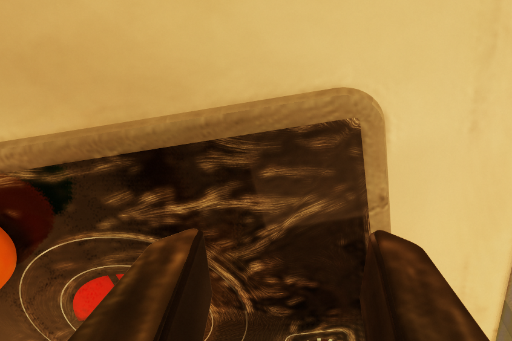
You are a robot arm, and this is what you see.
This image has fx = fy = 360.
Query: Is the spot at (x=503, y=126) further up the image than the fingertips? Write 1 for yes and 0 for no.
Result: 1.
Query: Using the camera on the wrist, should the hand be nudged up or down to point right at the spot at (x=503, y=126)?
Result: Camera frame says up.
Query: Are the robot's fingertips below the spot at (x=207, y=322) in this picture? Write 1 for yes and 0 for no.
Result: 0.
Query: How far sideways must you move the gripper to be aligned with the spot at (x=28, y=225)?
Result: 0.087 metres to the left.
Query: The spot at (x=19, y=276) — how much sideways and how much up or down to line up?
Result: Shift it 0.100 metres to the left and 0.038 metres down.
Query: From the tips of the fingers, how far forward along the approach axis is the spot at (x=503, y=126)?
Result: 0.033 metres along the approach axis.
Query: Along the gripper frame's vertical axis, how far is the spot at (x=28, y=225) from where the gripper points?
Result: In the tool frame, the vertical correction needed to align with the spot at (x=28, y=225) is 0.013 metres down.
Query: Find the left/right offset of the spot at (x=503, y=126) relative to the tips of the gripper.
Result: Best guess: 0.065 metres to the right.
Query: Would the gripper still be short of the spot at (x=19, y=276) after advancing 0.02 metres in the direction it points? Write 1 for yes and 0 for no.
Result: 1
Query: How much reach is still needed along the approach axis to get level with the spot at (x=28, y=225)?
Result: 0.029 metres.
